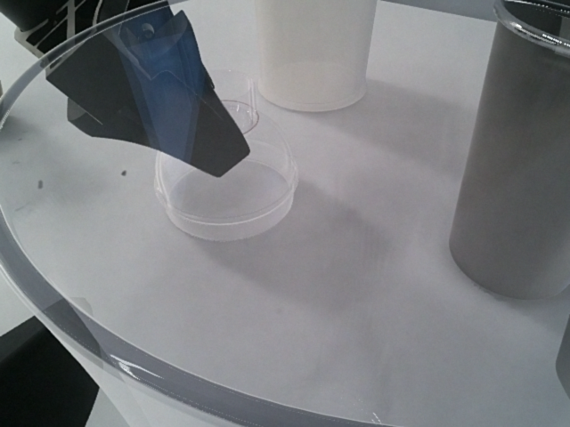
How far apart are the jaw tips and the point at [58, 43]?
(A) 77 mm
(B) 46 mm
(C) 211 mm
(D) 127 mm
D
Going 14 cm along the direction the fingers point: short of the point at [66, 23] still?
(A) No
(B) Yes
A
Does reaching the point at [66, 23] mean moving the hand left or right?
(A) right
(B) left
B
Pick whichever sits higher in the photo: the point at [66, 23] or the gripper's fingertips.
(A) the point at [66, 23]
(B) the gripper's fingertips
A
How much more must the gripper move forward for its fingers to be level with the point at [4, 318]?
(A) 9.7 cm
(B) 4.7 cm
A
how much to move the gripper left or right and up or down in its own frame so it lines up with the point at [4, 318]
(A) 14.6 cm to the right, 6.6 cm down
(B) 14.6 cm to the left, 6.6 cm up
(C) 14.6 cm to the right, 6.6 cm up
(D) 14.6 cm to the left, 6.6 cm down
D
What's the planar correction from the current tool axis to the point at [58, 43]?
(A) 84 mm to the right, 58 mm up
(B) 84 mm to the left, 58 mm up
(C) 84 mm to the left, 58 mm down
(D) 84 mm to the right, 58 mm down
B
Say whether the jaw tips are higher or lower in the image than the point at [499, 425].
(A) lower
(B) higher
B
